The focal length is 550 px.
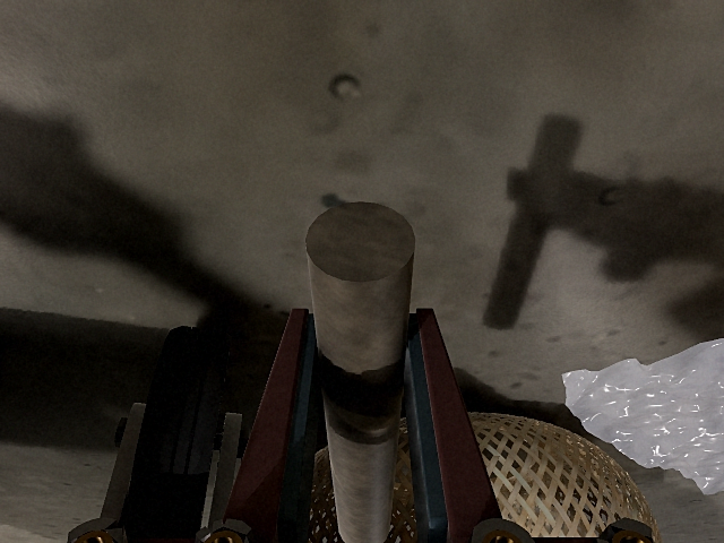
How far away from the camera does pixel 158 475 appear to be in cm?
32.9

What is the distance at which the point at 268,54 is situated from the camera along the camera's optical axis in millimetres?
278

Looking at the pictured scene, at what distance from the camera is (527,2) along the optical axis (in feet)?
0.848

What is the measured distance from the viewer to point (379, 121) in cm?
30.9

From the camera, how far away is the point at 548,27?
0.268 m

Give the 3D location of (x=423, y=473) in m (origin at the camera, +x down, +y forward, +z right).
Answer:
(0.035, 0.095, 0.011)

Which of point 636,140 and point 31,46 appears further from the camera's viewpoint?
point 636,140

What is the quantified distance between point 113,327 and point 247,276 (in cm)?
14.2

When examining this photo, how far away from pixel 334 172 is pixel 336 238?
0.785 feet

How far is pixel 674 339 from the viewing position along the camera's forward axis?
489mm

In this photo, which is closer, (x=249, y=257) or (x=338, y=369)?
(x=338, y=369)

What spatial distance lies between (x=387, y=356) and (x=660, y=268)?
0.365m

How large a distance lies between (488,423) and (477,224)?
9.49 inches

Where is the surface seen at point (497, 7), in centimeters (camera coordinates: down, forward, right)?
(-12.6, 26.0, 6.4)

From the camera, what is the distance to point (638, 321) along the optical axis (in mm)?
466

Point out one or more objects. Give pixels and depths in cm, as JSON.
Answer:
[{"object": "stick", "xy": [362, 353], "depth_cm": 11.6}]

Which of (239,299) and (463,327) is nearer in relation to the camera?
(239,299)

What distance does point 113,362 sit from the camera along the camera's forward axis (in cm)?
51.1
